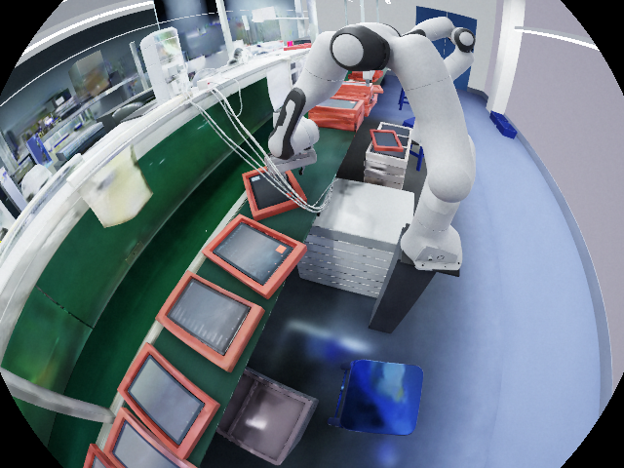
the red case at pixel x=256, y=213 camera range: 33.0 inches
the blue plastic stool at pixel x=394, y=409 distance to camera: 24.8 inches
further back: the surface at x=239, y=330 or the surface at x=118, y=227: the surface at x=118, y=227
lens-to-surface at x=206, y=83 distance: 25.1 inches
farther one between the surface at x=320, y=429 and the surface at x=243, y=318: the surface at x=320, y=429
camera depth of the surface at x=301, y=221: 32.7 inches
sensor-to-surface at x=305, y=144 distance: 28.0 inches
